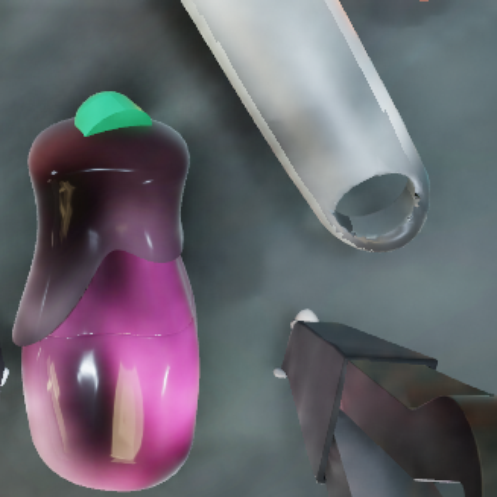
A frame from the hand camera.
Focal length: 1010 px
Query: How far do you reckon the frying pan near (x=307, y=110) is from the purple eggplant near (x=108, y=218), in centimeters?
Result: 4.1 cm
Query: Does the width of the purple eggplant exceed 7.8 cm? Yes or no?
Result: no
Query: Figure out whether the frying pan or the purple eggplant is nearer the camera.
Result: the frying pan
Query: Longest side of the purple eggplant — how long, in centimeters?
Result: 7.4 cm
